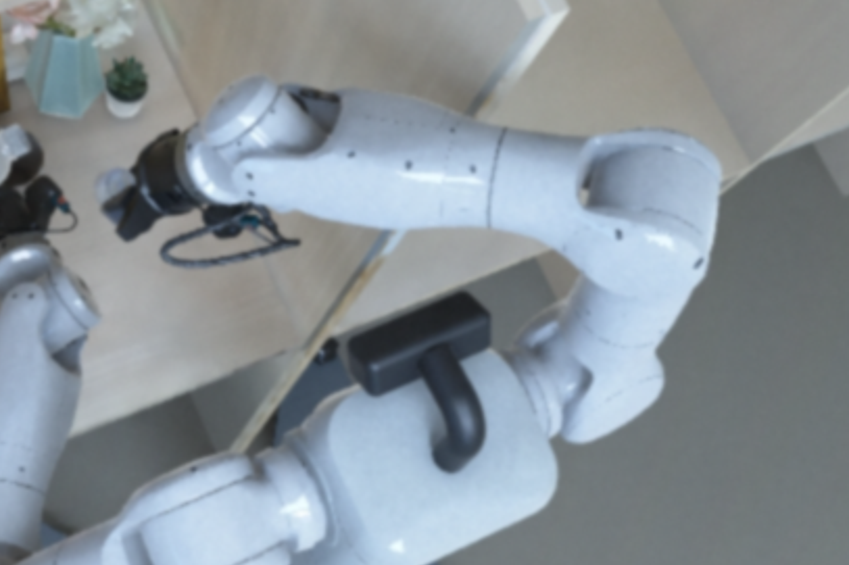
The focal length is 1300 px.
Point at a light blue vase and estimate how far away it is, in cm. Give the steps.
Pixel: (63, 61)
Edges: (25, 68), (101, 78)
Apparent size = sqrt((101 - 25)^2 + (78 - 68)^2) = 77 px
Actual size: about 10.2 cm
Distance = focal length * actual size / apparent size = 1300 * 10.2 / 77 = 172.2 cm
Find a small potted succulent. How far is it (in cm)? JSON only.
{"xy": [132, 90], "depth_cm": 176.7}
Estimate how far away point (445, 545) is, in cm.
112.2
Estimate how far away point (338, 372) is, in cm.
252.2
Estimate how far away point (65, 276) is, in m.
1.379
